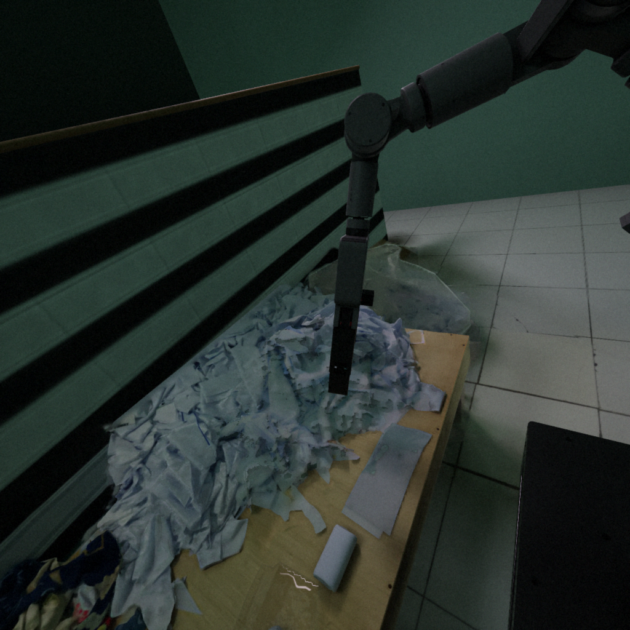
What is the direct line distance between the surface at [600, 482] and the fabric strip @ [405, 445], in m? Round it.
approximately 0.32 meters

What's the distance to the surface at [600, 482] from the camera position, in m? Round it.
approximately 0.46 meters

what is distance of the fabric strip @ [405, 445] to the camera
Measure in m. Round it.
approximately 0.67 meters

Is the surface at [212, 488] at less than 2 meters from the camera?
yep

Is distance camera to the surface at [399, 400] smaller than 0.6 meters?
nope

